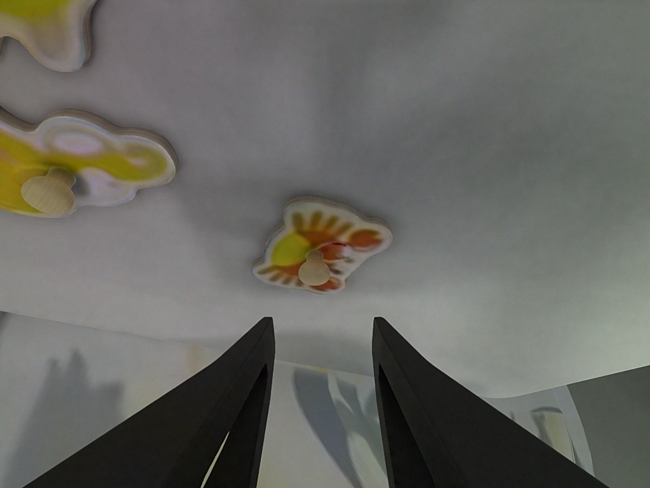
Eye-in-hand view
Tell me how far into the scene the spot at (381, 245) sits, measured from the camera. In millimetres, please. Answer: 129
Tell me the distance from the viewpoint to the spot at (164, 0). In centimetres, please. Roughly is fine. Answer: 7
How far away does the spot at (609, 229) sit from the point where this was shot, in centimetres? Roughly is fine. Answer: 13
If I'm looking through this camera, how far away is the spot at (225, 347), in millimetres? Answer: 226
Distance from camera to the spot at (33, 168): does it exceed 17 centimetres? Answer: nope
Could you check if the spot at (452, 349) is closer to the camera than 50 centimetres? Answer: yep
